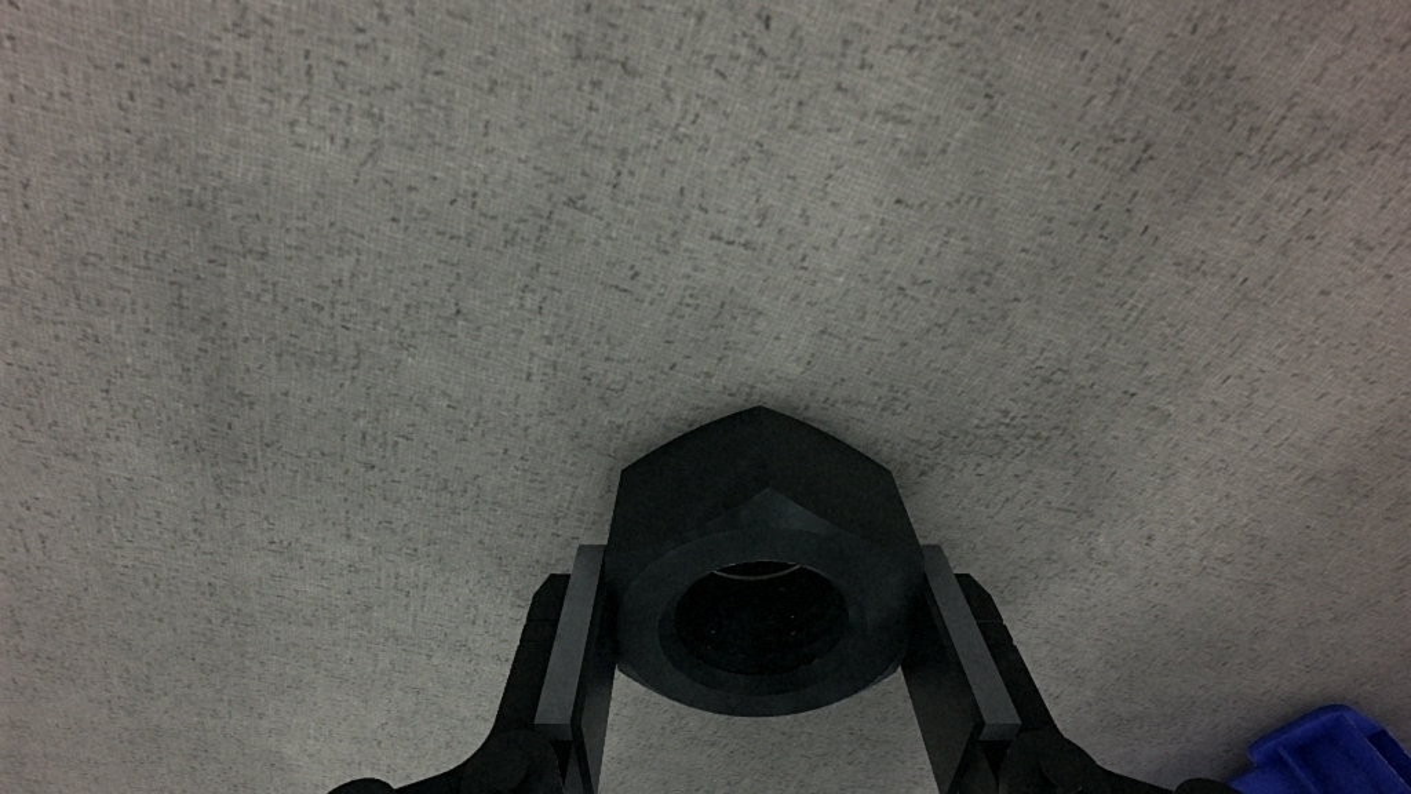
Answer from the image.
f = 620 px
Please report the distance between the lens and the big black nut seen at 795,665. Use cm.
12.3 centimeters

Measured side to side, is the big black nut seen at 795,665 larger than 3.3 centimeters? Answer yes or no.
yes

